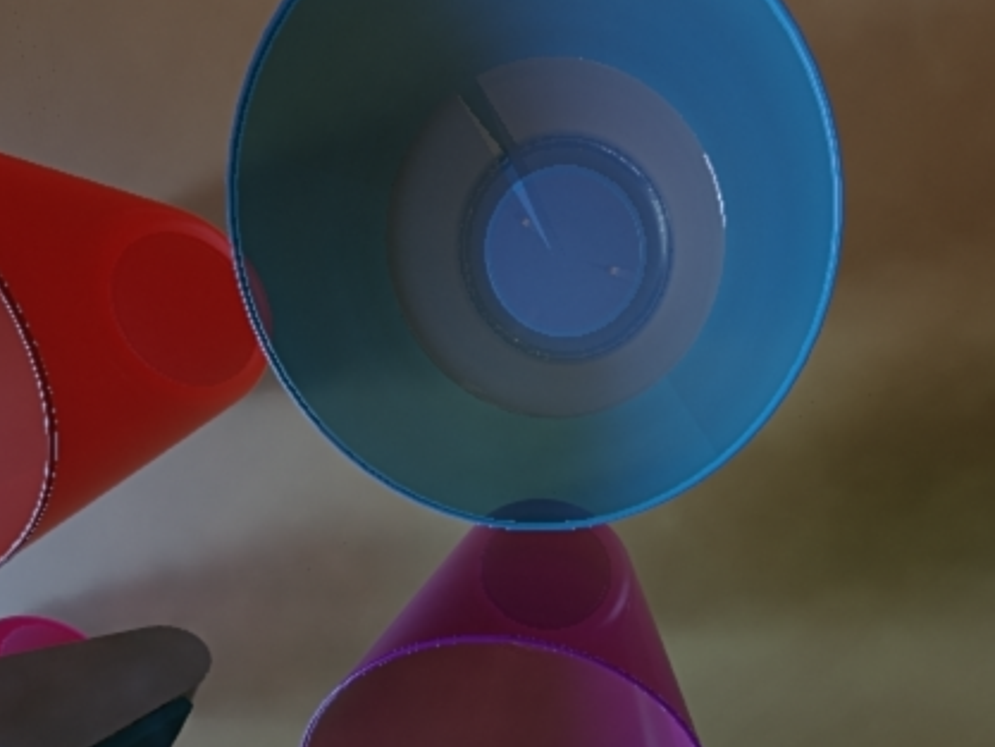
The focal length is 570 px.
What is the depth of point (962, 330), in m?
0.153
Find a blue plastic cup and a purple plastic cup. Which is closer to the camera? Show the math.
Blue plastic cup: at (643, 223), depth ≈ 11.0 cm
Purple plastic cup: at (528, 705), depth ≈ 17.2 cm
Compare the depths: 11.0 < 17.2
Answer: blue plastic cup
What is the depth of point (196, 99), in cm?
14.6
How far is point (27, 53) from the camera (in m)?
0.145
